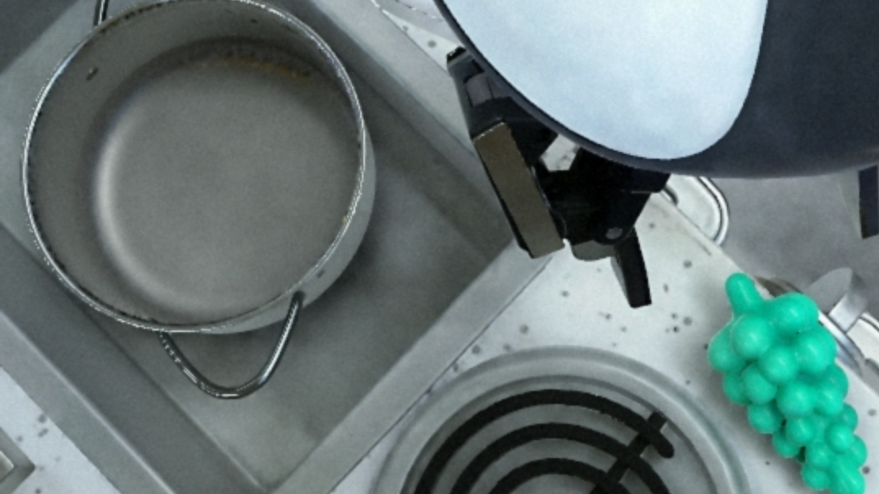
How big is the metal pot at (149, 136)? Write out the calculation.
Actual size ≈ 13.3 cm
Opposite edges: (51, 72), (345, 268)
Apparent size = √((345 - 51)² + (268 - 72)²) = 353 px
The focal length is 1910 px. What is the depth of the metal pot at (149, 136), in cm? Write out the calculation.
Distance = focal length × actual size / apparent size = 1910 × 13.3 / 353 = 72.0 cm
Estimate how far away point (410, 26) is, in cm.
70.8
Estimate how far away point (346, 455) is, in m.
0.669
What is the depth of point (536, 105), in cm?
29.6
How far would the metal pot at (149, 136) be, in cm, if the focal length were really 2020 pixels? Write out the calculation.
Distance = focal length × actual size / apparent size = 2020 × 13.3 / 353 = 76.1 cm
